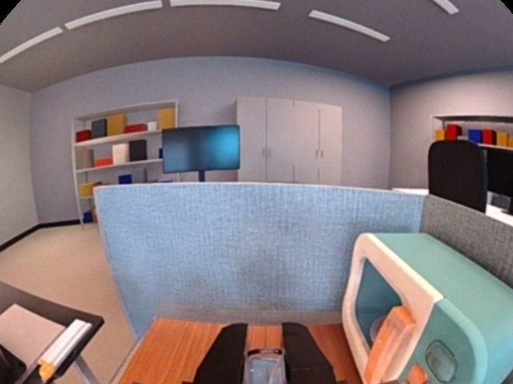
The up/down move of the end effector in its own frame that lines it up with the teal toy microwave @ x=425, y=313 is 1.8 cm down.
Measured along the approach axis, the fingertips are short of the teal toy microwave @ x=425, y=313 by 2.3 cm.
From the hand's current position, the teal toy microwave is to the right.
